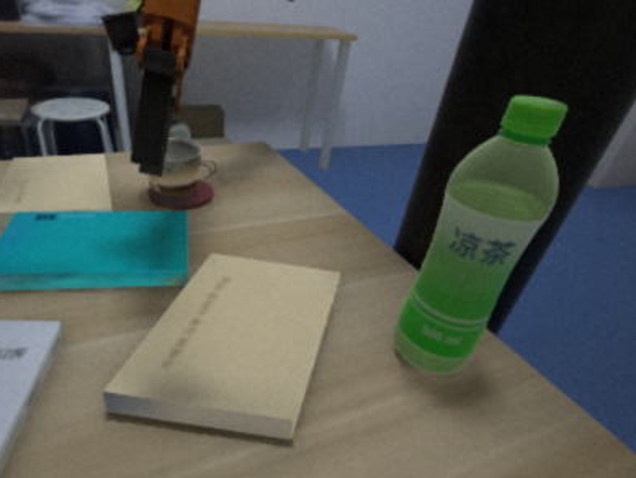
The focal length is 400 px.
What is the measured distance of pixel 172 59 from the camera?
0.273m

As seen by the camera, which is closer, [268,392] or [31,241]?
[268,392]

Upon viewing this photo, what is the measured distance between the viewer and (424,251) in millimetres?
481

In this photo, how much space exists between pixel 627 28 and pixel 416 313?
0.257 m

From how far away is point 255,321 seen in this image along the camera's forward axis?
1.100 ft

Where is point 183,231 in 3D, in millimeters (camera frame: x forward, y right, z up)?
(440, -156, 8)

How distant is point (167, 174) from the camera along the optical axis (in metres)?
0.501

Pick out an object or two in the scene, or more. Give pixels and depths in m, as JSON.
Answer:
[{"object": "green plastic bottle", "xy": [517, 172], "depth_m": 0.267}, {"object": "white stool", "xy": [67, 105], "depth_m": 1.663}, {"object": "teal book", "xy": [105, 238], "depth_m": 0.405}, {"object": "beige booklet", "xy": [244, 308], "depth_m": 0.346}]

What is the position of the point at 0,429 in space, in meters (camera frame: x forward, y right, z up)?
(0.217, -0.199, -0.120)

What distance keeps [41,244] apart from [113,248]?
0.074 metres

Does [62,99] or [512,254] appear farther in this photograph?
[62,99]

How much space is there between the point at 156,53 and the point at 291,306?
0.743ft

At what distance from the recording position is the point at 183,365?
28.2 centimetres

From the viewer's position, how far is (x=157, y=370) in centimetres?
27.3

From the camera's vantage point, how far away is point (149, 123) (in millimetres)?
291

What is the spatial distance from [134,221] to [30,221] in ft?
0.376

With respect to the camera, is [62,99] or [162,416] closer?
[162,416]

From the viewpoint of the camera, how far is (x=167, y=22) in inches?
11.96
